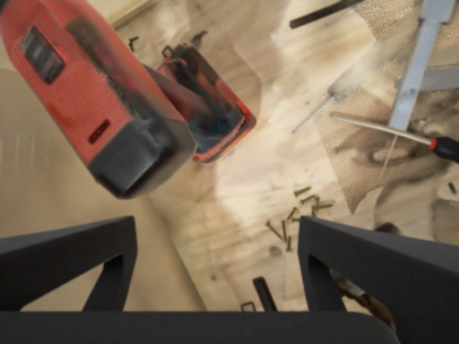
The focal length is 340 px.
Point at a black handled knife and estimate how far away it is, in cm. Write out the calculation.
Location: (444, 75)
Endpoints: (437, 69), (439, 89)
Apparent size = sqrt((439 - 437)^2 + (89 - 69)^2) = 20 px
Physical size ≈ 1.9 cm
Depth = focal length * physical size / apparent size = 340 * 1.9 / 20 = 32.3 cm
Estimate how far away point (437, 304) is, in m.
0.043
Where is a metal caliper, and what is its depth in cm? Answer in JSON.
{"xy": [419, 48], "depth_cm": 31.7}
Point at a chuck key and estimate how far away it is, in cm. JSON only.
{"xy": [298, 21], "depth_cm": 34.7}
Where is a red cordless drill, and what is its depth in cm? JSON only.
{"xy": [52, 47], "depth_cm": 16.7}
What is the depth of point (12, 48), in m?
0.176
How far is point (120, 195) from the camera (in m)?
0.169
